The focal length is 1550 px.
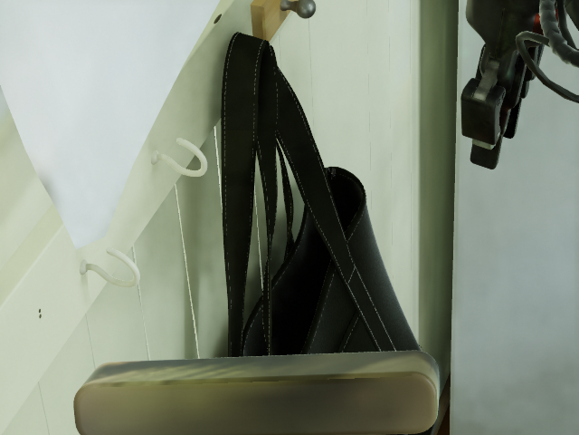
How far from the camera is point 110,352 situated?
4.103 ft

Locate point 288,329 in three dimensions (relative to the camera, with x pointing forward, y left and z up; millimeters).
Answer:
(1631, 1, -117)

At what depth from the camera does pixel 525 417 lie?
2.337 meters

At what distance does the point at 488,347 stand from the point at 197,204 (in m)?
0.998

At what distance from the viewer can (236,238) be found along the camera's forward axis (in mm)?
1343

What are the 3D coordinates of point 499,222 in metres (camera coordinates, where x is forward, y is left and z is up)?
(2.127, -0.288, -0.007)

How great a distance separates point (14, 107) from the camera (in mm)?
874

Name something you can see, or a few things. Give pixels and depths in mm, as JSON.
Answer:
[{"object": "black bag", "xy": [350, 275], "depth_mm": 1556}]

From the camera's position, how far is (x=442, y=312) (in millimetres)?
2474

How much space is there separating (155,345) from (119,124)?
1.327 feet

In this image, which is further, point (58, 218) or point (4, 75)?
point (58, 218)

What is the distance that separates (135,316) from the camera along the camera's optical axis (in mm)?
1285

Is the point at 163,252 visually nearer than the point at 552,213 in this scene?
Yes

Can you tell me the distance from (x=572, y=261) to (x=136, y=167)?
1070 millimetres

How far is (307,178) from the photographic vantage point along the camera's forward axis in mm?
1447

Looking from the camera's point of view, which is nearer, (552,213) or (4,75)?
(4,75)

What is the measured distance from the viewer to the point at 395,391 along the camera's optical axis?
721mm

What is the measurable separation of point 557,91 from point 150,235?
37.9 cm
